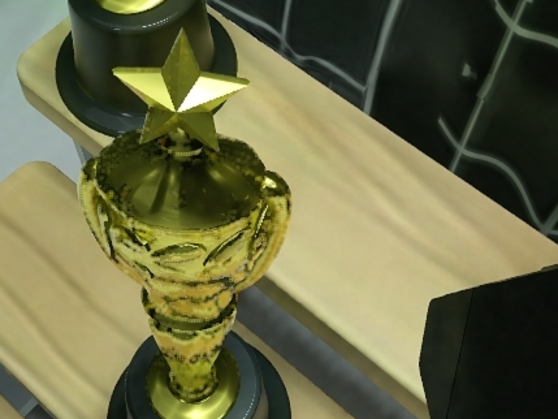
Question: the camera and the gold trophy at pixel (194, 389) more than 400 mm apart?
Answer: no

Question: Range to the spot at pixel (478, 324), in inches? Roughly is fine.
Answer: 3 in

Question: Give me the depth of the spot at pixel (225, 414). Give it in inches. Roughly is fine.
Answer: 7 in

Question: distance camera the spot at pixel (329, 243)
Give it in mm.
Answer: 197 mm

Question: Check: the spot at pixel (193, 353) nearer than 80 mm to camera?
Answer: no

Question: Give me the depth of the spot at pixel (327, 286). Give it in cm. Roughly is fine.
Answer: 19 cm

